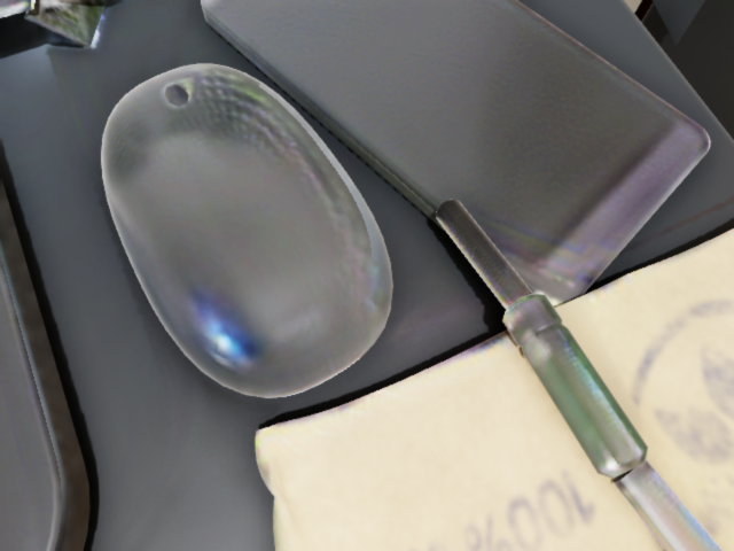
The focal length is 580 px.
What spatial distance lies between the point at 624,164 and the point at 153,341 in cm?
14.2

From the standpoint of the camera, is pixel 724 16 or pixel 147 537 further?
pixel 724 16

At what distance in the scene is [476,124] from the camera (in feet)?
0.570

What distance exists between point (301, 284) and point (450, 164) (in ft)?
0.208

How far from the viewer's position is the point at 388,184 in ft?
0.577

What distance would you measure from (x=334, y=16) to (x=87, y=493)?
153mm

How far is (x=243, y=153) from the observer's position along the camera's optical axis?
5.56 inches

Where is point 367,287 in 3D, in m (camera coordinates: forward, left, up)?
(0.137, 0.000, -0.003)

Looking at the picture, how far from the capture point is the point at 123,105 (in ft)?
0.509

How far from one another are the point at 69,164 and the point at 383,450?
0.409 feet

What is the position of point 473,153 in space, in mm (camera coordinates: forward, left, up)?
(170, -31, 35)

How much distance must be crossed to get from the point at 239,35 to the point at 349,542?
0.149 m

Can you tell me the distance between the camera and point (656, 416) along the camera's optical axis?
0.133m

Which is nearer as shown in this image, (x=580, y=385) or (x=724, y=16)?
(x=580, y=385)

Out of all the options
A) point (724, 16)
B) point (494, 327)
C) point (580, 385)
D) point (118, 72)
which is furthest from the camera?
point (724, 16)

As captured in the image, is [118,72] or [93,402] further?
[118,72]

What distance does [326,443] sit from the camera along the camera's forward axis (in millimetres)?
132

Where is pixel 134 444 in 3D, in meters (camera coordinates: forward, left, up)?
(0.145, 0.058, -0.042)

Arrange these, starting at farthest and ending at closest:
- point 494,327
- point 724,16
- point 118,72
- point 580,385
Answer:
point 724,16 → point 118,72 → point 494,327 → point 580,385

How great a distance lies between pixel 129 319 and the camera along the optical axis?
0.515 ft

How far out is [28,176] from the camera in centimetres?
17.2

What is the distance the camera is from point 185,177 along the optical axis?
0.138 metres

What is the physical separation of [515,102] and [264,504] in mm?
133
